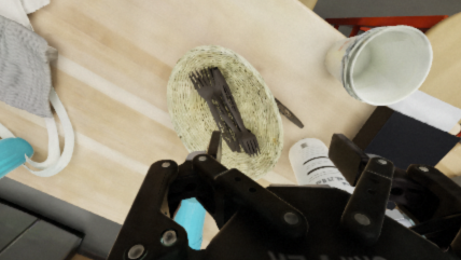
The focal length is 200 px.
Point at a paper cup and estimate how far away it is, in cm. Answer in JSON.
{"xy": [404, 56], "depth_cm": 22.9}
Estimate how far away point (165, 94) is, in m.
0.349
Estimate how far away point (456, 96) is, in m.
0.512
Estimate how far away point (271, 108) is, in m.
0.304
